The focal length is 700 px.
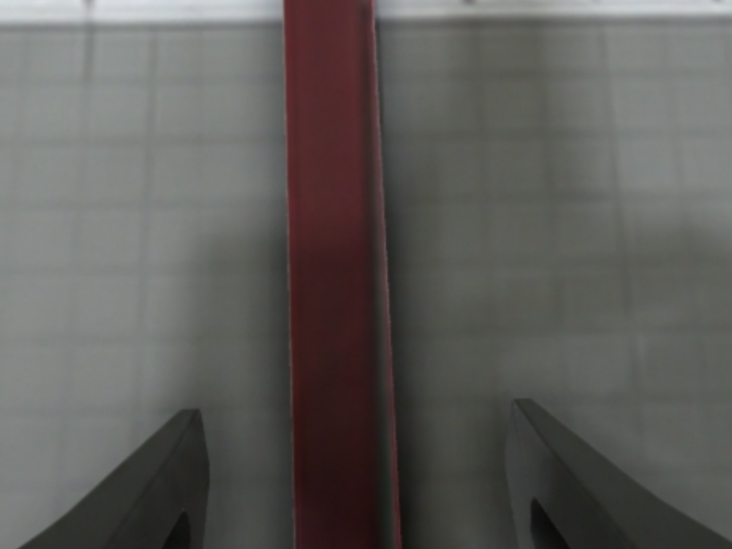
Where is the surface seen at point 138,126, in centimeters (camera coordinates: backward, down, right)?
(-13.4, -2.9, -4.4)

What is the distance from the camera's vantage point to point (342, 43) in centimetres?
13.0

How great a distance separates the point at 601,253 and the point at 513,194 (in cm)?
2.0

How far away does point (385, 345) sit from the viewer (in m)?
0.121

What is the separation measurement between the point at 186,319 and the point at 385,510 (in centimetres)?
4.8

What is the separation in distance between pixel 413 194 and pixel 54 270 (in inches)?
2.68

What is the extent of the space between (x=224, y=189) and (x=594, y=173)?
0.071m

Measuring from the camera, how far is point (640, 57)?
138mm

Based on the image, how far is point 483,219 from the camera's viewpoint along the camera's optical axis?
0.433 feet

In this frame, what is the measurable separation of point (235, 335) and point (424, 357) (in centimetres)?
3.4

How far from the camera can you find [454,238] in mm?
131

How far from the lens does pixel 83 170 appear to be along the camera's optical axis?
0.435 ft

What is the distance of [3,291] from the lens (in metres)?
0.128

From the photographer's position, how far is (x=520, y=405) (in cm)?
10.3

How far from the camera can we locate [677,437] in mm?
126

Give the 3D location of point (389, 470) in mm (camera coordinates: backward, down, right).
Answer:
(-117, 32, 4)

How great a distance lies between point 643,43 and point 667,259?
0.044 meters

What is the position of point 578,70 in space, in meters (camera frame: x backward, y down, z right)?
(-0.138, -0.041, 0.042)
